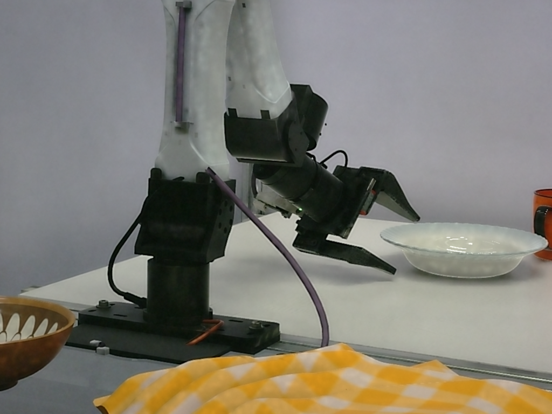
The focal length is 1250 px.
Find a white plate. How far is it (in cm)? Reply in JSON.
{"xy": [465, 260], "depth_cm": 151.3}
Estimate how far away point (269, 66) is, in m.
1.339
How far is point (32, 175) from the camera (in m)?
1.546
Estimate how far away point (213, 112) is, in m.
1.233
